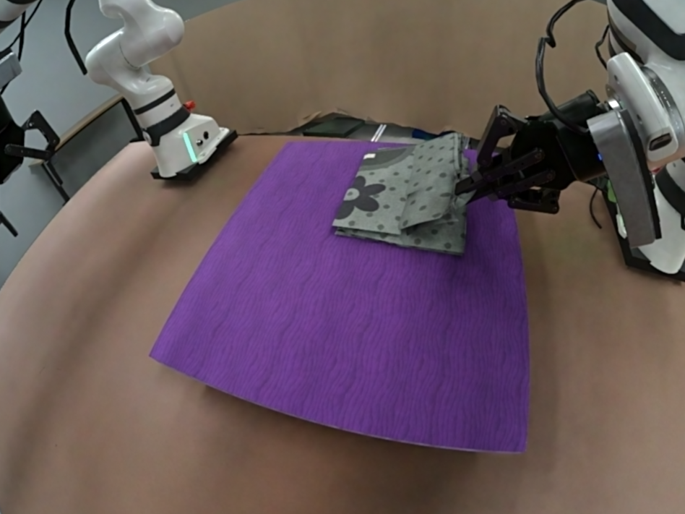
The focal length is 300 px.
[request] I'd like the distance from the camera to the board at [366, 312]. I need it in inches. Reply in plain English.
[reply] The distance from the camera to the board at [366, 312] is 12.0 in.
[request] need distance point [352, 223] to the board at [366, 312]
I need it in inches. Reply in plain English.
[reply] Going straight from point [352, 223] to the board at [366, 312] covers 4.6 in.
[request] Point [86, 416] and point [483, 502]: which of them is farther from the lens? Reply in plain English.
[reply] Of point [86, 416] and point [483, 502], the one sitting further away is point [86, 416].
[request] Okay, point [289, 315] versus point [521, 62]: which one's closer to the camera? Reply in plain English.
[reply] Between point [521, 62] and point [289, 315], the nearer to the camera turns out to be point [289, 315].
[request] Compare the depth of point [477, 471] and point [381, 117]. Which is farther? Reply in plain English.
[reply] Of point [477, 471] and point [381, 117], the camera is farther from point [381, 117].
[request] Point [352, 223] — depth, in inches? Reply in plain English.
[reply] Point [352, 223] appears at a camera distance of 14.5 in.
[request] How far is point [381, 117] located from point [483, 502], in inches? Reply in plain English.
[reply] As the crow flies, point [381, 117] to point [483, 502] is 82.7 in.
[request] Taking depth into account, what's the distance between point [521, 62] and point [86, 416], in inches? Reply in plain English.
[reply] The real-world distance between point [521, 62] and point [86, 416] is approximately 87.1 in.
